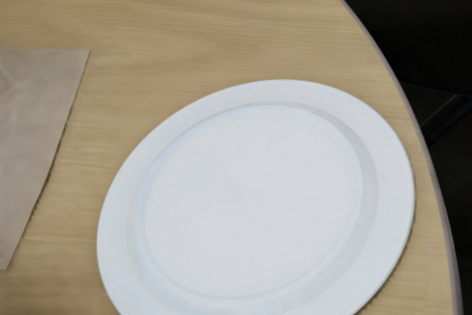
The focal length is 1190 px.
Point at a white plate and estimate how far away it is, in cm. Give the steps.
Pixel: (301, 215)
Edge pixels: (108, 294), (403, 146)
Apparent size = √((403 - 108)² + (294 - 146)²) = 330 px
Physical size ≈ 18.8 cm
Distance from the camera = focal length × physical size / apparent size = 1190 × 18.8 / 330 = 67.8 cm
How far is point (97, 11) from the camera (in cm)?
79.8
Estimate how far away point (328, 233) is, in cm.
65.3
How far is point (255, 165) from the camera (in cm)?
68.8
